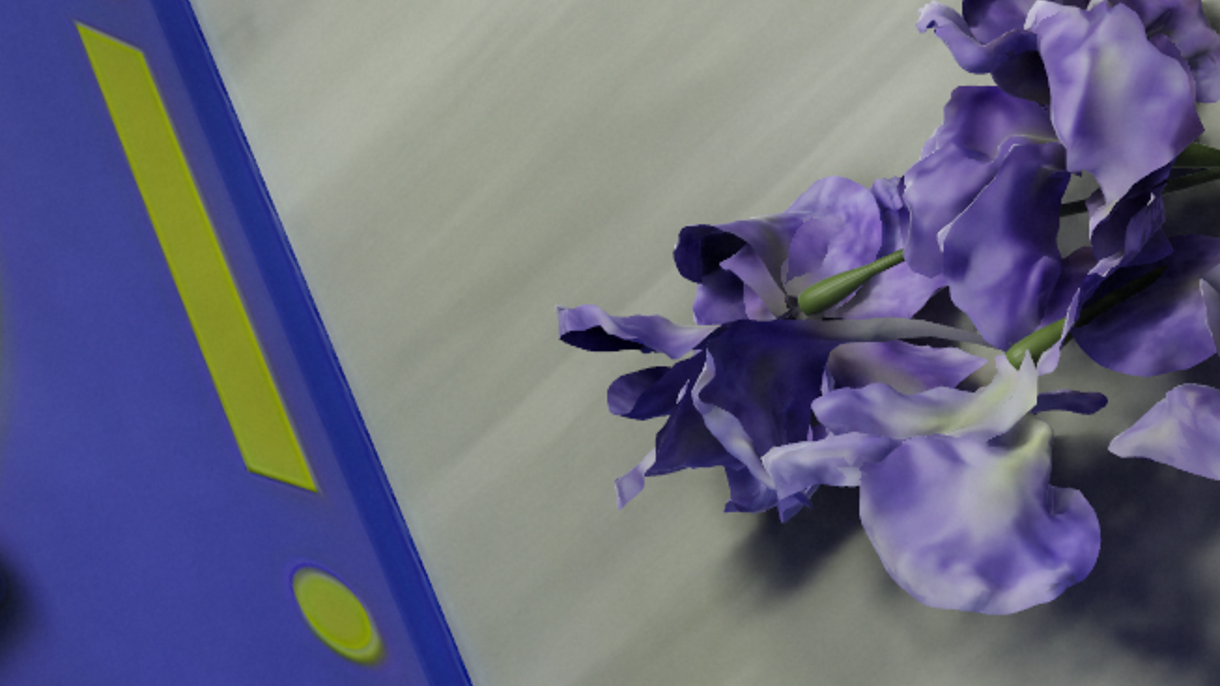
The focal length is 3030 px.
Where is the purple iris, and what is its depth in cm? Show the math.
Pixel: (1032, 28)
Endpoints: (928, 3), (1173, 248)
Apparent span = √((1173 - 928)² + (248 - 3)²) = 346 px
Physical span ≈ 9.9 cm
Depth = focal length × physical span / apparent span = 3030 × 9.9 / 346 = 86.7 cm
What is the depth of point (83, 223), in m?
1.043
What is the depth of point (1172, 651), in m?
0.886
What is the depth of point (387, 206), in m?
1.121
